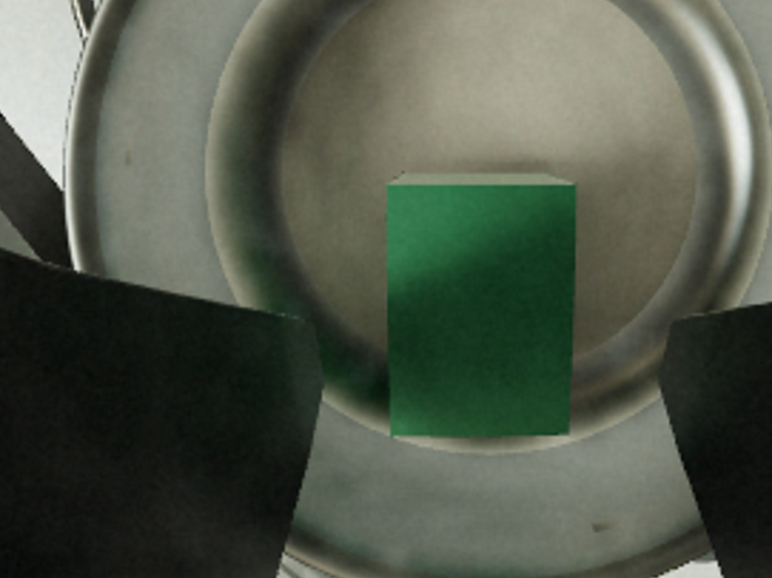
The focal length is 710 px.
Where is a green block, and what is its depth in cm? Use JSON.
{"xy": [442, 269], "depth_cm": 9.9}
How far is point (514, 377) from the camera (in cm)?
10.0
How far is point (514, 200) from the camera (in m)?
0.098
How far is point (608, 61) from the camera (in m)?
0.136
